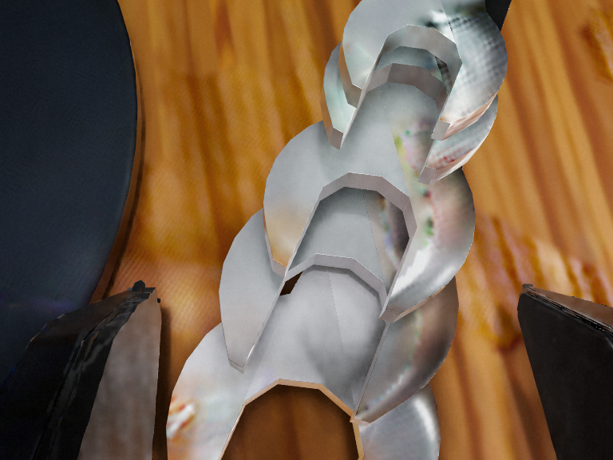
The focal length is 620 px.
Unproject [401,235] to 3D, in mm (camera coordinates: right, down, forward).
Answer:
(17, 1, 109)

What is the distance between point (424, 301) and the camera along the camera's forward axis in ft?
0.29

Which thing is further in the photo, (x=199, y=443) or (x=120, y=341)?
(x=199, y=443)

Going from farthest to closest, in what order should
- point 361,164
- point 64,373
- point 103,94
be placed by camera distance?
1. point 103,94
2. point 361,164
3. point 64,373

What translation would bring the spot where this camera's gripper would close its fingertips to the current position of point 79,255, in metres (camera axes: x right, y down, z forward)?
(-0.046, -0.007, 0.003)

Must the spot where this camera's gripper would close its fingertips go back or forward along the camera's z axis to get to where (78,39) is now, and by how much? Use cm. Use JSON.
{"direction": "forward", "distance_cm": 2.0}

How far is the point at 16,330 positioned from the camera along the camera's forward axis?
106 millimetres

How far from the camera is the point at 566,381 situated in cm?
9.1

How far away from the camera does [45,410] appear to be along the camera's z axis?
2.60 inches

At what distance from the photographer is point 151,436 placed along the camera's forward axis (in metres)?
0.09

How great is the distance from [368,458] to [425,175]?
1.96 inches

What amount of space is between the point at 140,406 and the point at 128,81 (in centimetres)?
6.9

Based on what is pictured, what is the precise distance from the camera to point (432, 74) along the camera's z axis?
0.08 meters

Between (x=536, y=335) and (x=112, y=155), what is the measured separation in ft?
0.28

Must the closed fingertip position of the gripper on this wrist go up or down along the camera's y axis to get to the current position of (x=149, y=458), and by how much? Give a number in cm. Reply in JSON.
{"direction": "down", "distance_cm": 2.2}

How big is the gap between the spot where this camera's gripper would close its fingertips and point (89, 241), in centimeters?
4.6

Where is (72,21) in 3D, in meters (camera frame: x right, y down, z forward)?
(-0.049, -0.044, 0.131)

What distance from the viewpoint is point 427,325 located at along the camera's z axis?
0.10 meters

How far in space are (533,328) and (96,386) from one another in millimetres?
69

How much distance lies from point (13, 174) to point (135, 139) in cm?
2.3

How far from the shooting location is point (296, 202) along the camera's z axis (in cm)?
9.2

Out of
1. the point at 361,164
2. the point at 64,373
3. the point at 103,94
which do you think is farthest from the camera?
the point at 103,94

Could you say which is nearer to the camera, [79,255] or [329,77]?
[329,77]

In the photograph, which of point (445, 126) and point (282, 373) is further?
point (282, 373)

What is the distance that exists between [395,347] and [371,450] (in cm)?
1.8

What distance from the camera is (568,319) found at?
0.09 meters

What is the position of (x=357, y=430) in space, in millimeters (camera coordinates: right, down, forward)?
(9, 34, 105)
